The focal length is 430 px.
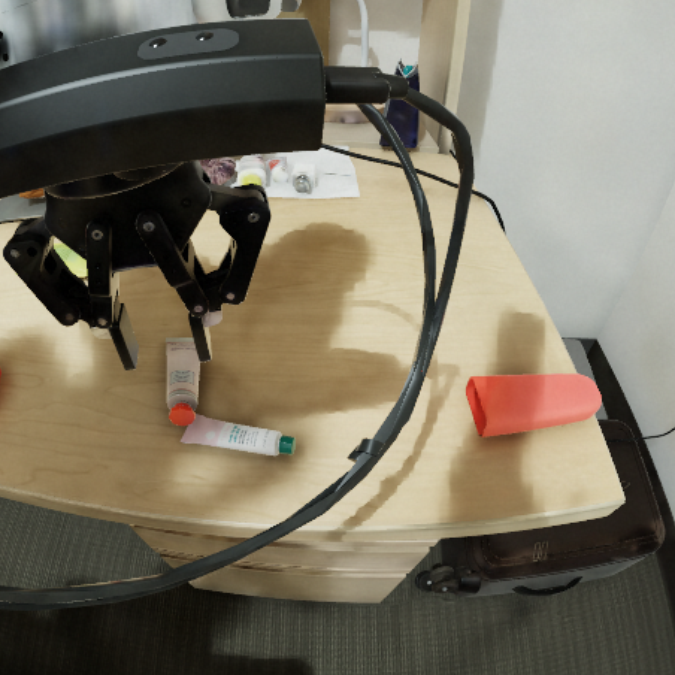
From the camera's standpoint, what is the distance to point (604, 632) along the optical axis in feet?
2.429

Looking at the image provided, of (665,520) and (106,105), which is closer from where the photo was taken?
(106,105)

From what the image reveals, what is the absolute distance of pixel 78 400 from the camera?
270 millimetres

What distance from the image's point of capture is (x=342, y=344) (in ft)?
1.064

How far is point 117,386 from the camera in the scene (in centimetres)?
28.2

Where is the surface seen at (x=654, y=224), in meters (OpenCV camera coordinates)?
(0.916, -0.316, 0.972)

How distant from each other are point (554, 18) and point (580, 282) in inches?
29.39

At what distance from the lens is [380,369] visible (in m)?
0.309

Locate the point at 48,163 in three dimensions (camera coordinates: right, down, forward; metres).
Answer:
(-0.063, -0.038, 0.074)

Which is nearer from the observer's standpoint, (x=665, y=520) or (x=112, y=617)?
(x=112, y=617)

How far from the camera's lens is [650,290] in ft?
3.349

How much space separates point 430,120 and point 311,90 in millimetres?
674

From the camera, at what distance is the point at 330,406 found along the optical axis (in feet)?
0.930

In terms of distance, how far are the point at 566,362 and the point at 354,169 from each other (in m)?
0.372

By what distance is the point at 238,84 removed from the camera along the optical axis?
0.074 metres

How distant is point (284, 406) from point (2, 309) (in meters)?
0.306

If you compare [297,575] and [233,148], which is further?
[297,575]
